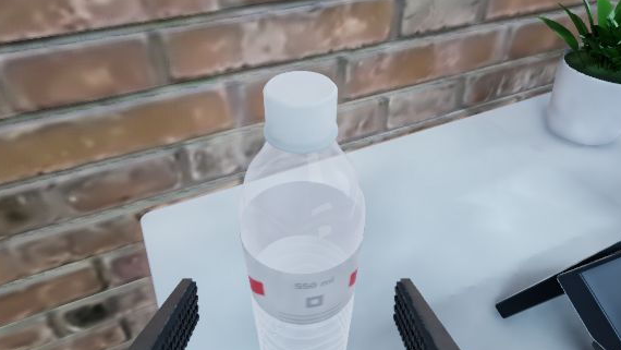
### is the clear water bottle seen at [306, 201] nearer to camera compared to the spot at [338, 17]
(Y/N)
Y

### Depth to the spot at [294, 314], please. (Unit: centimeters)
22cm

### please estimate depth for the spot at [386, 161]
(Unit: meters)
0.50m

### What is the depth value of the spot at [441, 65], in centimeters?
50cm

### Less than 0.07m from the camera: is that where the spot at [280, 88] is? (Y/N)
N

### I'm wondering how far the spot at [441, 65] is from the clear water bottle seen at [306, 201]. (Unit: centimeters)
39cm

